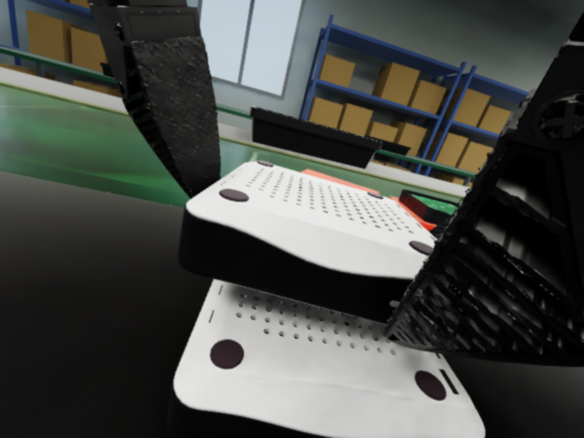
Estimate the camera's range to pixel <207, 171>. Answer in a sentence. In camera coordinates, pixel <207, 171> has a depth of 4.8 in.
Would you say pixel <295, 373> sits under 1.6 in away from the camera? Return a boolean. false
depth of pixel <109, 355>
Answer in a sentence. Pixel <109, 355> sits 3.9 in from the camera.
